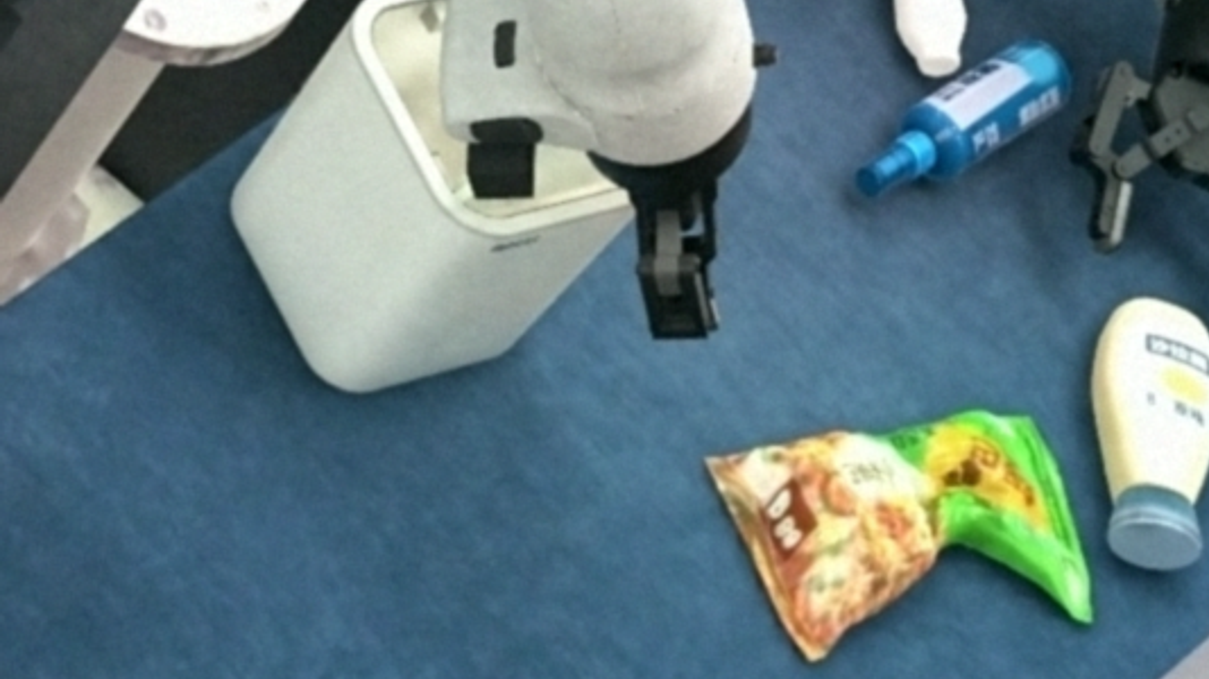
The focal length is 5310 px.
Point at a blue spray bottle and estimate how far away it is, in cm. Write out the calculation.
Location: (972, 102)
Edge pixels: (966, 74), (1007, 140)
Span in pixels = sqrt((1007 - 966)**2 + (140 - 74)**2) = 78 px
Actual span ~ 4.3 cm
Distance = focal length * actual span / span in pixels = 5310 * 4.3 / 78 = 292.7 cm
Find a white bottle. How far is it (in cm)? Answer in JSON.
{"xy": [933, 41], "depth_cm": 295.3}
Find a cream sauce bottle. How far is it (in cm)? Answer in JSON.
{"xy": [1160, 370], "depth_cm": 287.9}
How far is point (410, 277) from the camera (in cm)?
257.1
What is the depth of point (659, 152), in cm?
220.2
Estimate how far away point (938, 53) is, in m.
2.949
